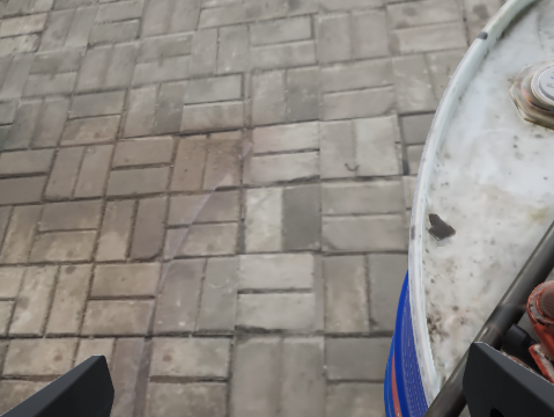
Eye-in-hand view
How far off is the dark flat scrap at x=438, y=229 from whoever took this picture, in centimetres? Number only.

25.4

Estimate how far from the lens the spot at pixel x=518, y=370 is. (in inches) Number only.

3.5

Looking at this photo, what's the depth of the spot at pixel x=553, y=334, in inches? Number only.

7.1

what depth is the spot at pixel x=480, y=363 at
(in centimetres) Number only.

10.0

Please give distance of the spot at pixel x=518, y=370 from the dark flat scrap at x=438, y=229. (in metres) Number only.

0.172

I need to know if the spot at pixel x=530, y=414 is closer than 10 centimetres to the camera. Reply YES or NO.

YES

